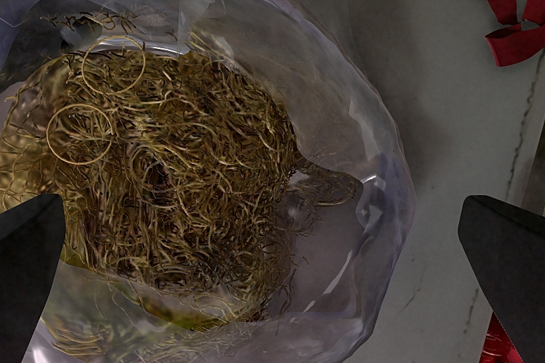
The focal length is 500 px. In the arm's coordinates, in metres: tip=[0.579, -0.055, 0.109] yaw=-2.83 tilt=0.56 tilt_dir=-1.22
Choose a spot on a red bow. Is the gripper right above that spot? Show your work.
Red bow: at (520, 49)
Spot straight below the gripper: (239, 223)
Error right in the image: about 0.162 m
Error up in the image: about 0.100 m
Image right, in the arm's axes = (cos(yaw), sin(yaw)) = (cos(-2.83), sin(-2.83)) = (-0.952, -0.307)
Image up, in the arm's axes = (-sin(yaw), cos(yaw)) = (0.307, -0.952)
Move = error right * image right + error up * image up = 0.162 * (-0.952, -0.307) + 0.100 * (0.307, -0.952) = (-0.124, -0.145) m
Target = tip + move = (0.579, -0.055) + (-0.124, -0.145) = (0.455, -0.200) m
Length of the move = sqrt((-0.124)^2 + (-0.145)^2) = 0.191 m
Lined up (within 0.02 m)? 0.191 >= 0.02, so no
